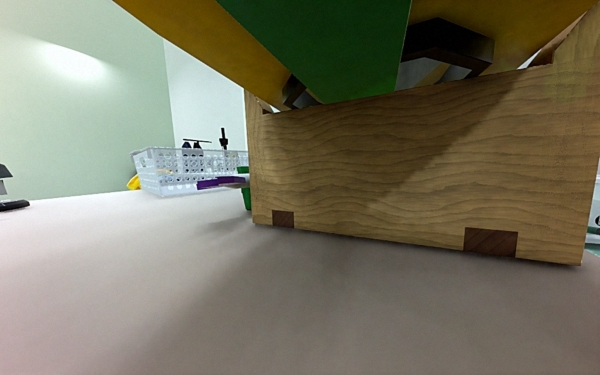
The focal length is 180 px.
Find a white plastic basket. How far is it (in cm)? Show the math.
Pixel: (151, 174)
Edge pixels: (187, 194), (189, 148)
Size in the image = sqrt((189 - 187)**2 + (194 - 148)**2) = 46 px
Physical size ~ 7.6 cm
Depth = focal length * physical size / size in the image = 180 * 7.6 / 46 = 29.7 cm
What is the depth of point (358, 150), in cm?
9.8
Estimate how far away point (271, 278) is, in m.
0.071
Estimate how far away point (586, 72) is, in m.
0.063
